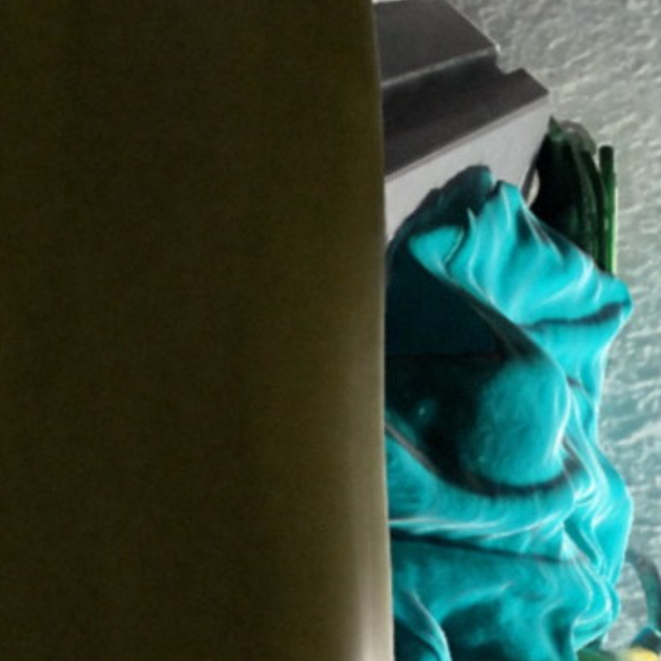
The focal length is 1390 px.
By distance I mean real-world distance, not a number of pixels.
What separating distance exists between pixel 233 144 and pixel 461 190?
0.27m

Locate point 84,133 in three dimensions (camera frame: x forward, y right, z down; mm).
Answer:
(62, -11, -9)

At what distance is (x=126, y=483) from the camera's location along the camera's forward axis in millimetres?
66

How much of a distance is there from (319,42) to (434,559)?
0.20m

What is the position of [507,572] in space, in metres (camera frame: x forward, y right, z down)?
(0.264, 0.033, 0.046)

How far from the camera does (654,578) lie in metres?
0.40

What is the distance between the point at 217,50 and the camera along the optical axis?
0.209 ft

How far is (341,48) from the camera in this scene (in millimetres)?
67

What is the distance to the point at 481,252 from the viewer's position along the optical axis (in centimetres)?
30.7

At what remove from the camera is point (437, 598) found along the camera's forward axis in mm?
257

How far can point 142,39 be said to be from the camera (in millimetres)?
62

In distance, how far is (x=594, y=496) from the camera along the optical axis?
1.020 feet

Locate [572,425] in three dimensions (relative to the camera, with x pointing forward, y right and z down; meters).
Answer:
(0.342, 0.058, 0.023)

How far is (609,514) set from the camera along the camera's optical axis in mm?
352

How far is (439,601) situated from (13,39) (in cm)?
20.9
